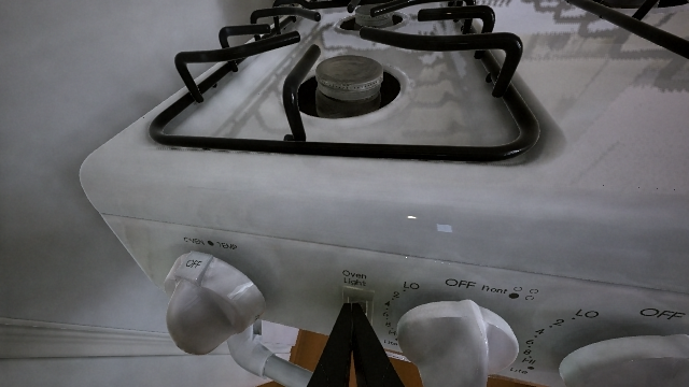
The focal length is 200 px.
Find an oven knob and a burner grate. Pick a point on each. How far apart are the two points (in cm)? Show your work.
Oven knob: at (225, 296), depth ≈ 10.2 cm
Burner grate: at (482, 44), depth ≈ 9.9 cm
Gap in the image plane ≈ 18.0 cm
Depth gap = 10.2 − 9.9 = 0.3 cm
Total distance = √(gap in the image plane² + depth gap²) = √(18.0² + 0.3²) = 18.0 cm
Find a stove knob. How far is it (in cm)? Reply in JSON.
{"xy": [460, 327], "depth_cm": 8.0}
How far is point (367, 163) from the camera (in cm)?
9.1
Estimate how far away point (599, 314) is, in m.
0.083
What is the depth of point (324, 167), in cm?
9.3
